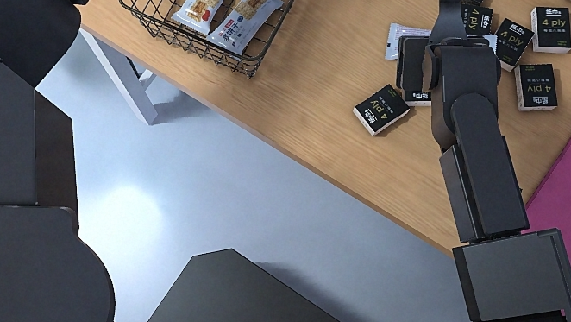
Operator: The spot at column 254, row 316 vs the black tissue pack at column 545, row 28: is the first one farther from the camera? Answer yes or no.
Robot: yes
Operator: Is the spot at column 8, row 147 or the pale blue snack packet at column 245, row 22 the nearer one?
Robot: spot at column 8, row 147
Operator: What depth would a depth sensor at the camera report for the spot at column 268, row 55? (in mm)
Robot: 955
Operator: Which is at less depth: the spot at column 63, row 226 or the spot at column 411, row 217?
Robot: spot at column 63, row 226
Operator: What's the z-distance of the spot at column 162, row 42 from the camera? (in mm)
Robot: 959
